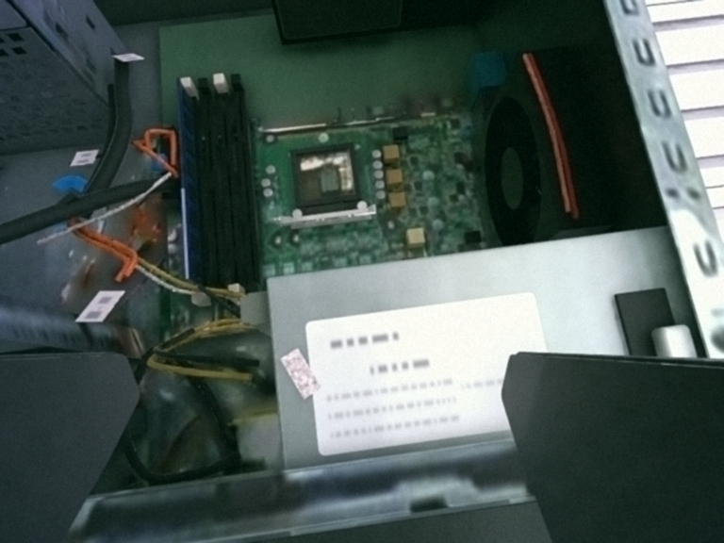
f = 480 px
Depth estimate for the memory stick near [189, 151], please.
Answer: Approximately 31.5 centimetres.
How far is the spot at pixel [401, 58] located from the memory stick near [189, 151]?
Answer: Approximately 16.7 centimetres.
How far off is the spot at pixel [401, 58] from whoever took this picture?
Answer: Approximately 35.7 centimetres.
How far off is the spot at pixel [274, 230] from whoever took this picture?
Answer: Approximately 32.6 centimetres.
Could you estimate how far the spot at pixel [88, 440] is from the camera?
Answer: Approximately 7.9 centimetres.
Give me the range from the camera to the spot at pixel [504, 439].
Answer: Approximately 16.0 centimetres.
